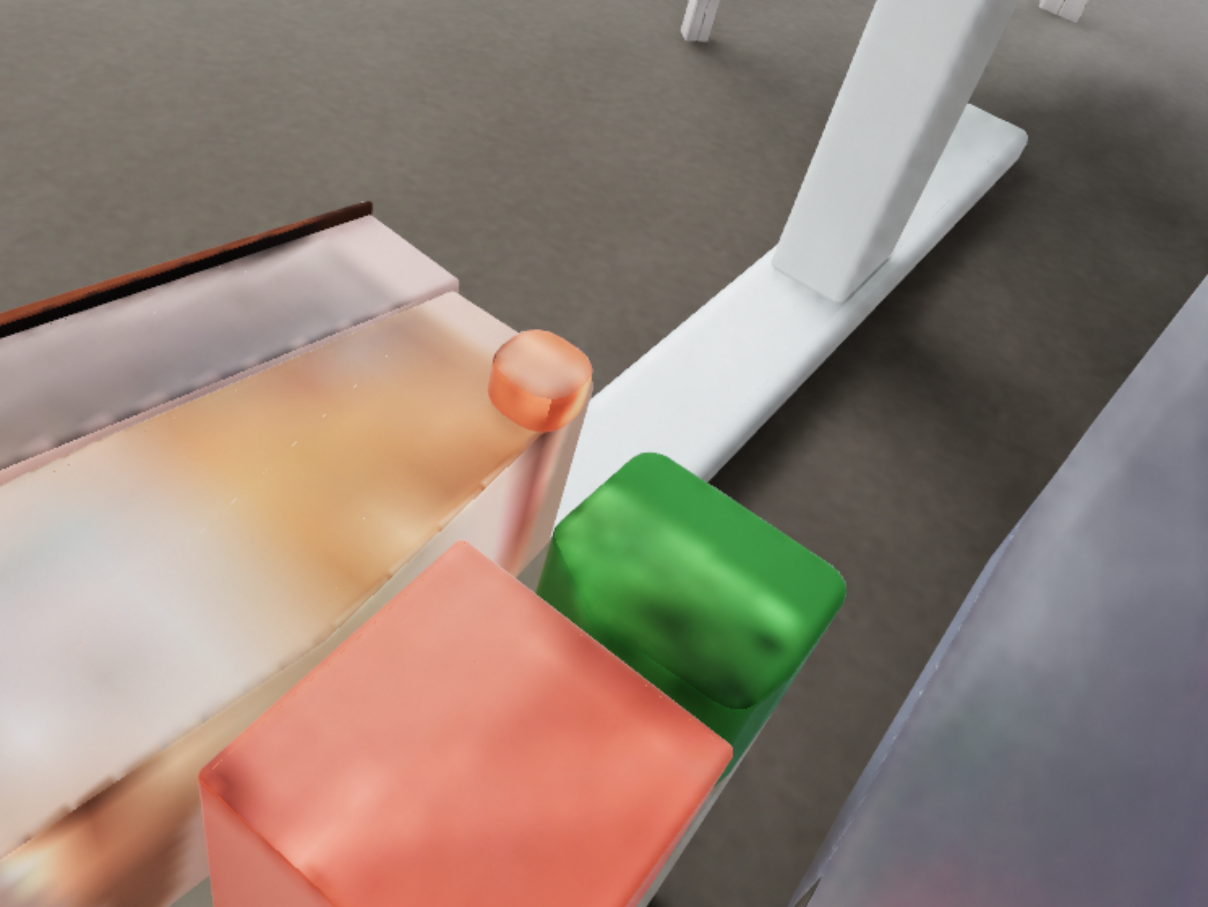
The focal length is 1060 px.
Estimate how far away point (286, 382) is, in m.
0.26
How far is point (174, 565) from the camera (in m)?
0.22
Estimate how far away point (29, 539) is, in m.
0.21
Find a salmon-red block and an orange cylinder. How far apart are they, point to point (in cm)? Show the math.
Salmon-red block: pixel (544, 755), depth ≈ 20.2 cm
Orange cylinder: pixel (532, 386), depth ≈ 25.2 cm
Difference in the image plane ≈ 7.1 cm
Depth difference = 25.2 - 20.2 = 5.0 cm
Total distance = √(difference in the image plane² + depth difference²) = √(7.1² + 5.0²) = 8.7 cm
